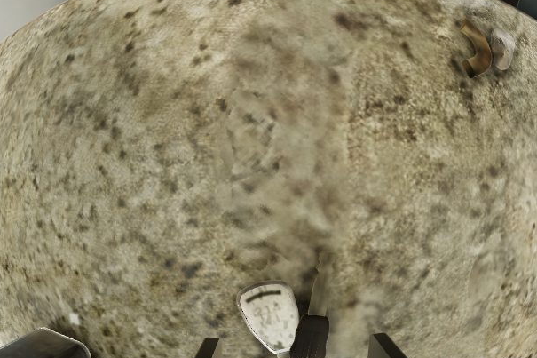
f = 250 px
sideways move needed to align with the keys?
Left: 16 mm
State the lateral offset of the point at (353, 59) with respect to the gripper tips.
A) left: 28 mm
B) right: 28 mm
B) right: 28 mm
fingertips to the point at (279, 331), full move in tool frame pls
Left: 7 mm, then up: 5 mm, then forward: 14 mm
